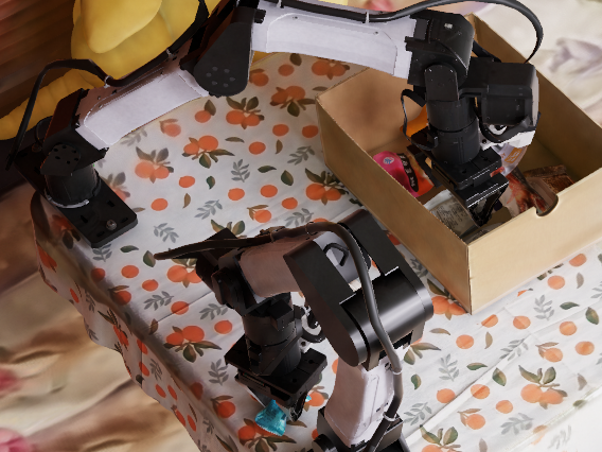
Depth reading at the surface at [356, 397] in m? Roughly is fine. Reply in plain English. Close to 2.1 m.
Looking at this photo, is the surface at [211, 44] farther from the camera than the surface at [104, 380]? No
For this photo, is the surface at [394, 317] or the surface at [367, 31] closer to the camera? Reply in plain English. The closer one is the surface at [394, 317].
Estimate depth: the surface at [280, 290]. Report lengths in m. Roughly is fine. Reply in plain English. About 2.1 m.
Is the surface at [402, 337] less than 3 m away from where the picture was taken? Yes
